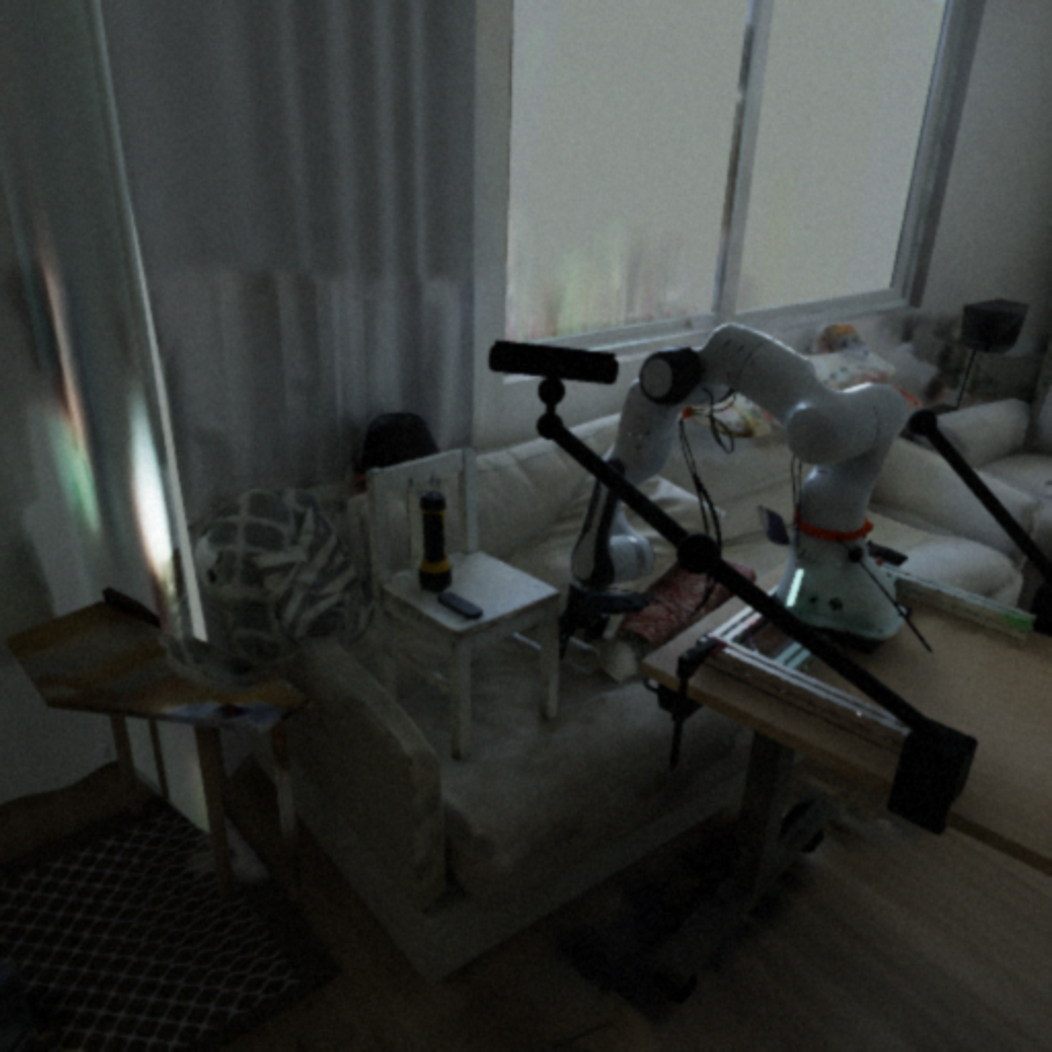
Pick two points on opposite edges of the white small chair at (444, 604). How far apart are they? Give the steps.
True span: about 38.9 cm
Endpoints: (374, 609), (558, 598)
Span in pixels = sqrt((558 - 374)^2 + (609 - 598)^2) = 184 px
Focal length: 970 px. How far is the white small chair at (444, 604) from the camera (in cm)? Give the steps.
Depth = focal length * true span / span in pixels = 970 * 38.9 / 184 = 205.1 cm
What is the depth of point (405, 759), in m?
1.656
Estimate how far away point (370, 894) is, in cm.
198.8
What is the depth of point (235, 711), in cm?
180.6
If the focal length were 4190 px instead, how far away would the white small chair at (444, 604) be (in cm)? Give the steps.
Depth = focal length * true span / span in pixels = 4190 * 38.9 / 184 = 885.8 cm
